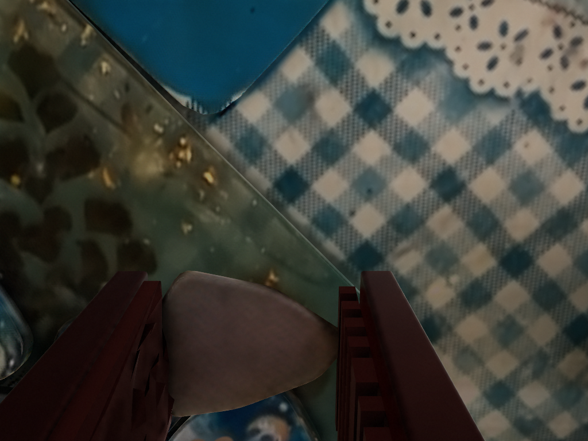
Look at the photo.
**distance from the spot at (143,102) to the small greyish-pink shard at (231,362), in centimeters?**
That's roughly 9.6 cm.

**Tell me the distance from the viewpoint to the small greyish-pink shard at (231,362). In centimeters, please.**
Looks like 7.2 cm.

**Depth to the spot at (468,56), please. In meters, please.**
About 0.147 m from the camera.

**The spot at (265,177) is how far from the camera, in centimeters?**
The camera is 15.8 cm from the spot at (265,177).

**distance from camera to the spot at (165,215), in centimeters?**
I'd say 15.7 cm.

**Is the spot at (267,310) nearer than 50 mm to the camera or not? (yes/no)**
no

